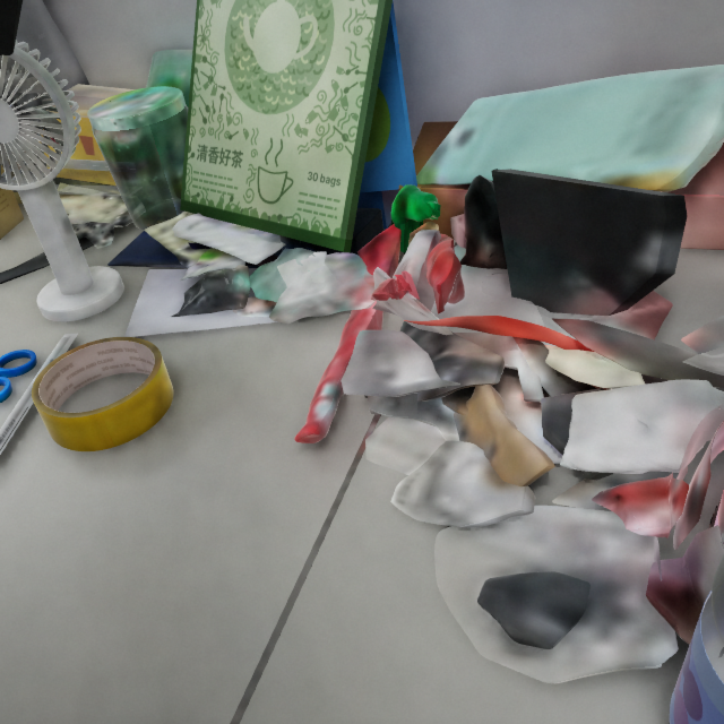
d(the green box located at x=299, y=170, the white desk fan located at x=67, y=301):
223 millimeters.
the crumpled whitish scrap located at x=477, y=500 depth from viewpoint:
367 millimeters.
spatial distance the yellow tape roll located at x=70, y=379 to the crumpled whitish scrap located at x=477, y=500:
304 millimeters.
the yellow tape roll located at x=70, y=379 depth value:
499 millimeters.
